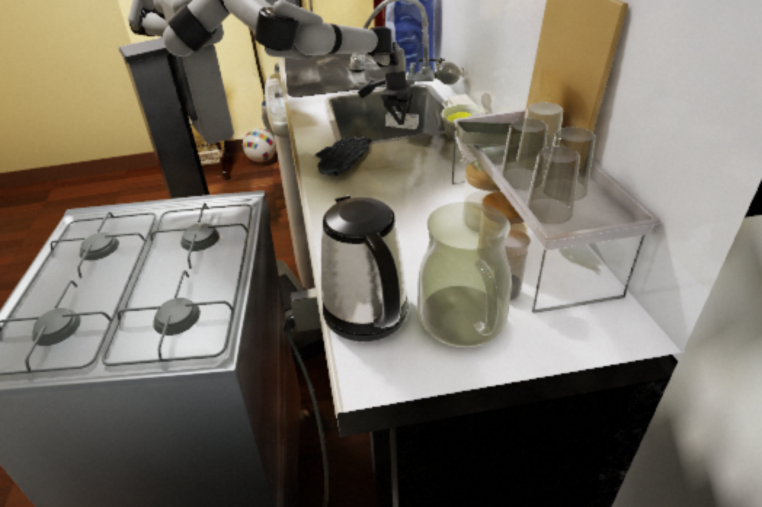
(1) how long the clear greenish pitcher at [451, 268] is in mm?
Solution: 227 millimeters
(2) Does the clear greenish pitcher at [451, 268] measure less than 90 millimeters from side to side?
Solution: no
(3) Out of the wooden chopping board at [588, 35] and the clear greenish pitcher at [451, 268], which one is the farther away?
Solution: the wooden chopping board
